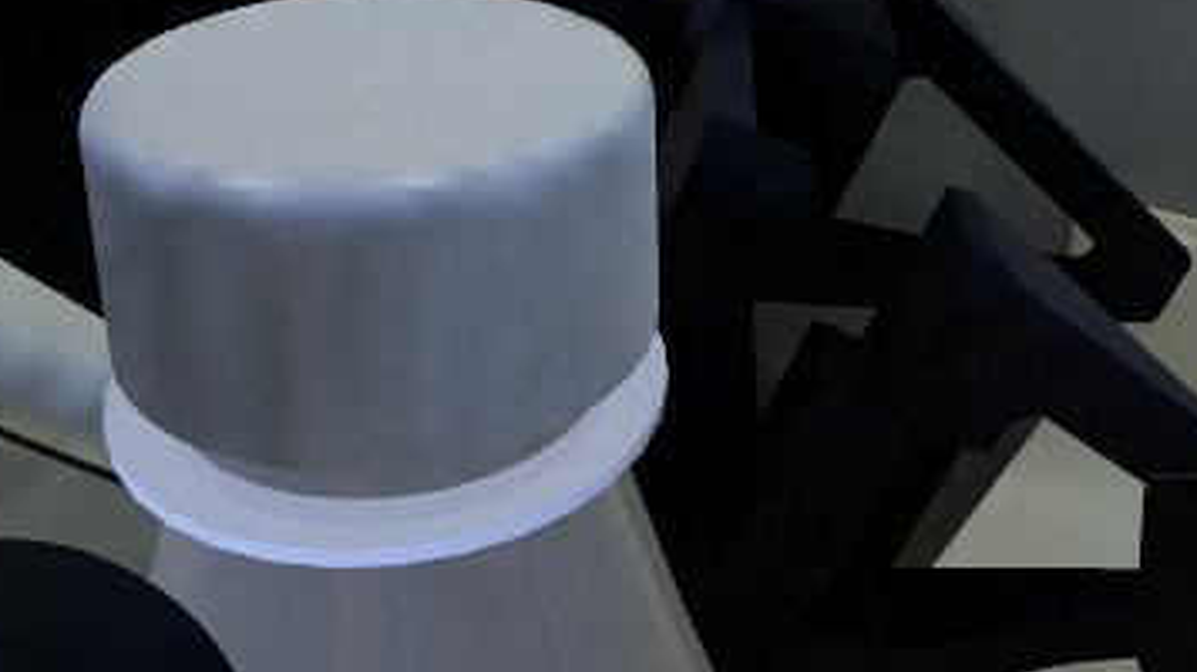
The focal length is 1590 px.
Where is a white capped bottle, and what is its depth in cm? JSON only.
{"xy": [458, 149], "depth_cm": 7.6}
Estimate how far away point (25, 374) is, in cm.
42.0
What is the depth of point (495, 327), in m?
0.076
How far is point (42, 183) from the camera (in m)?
0.189
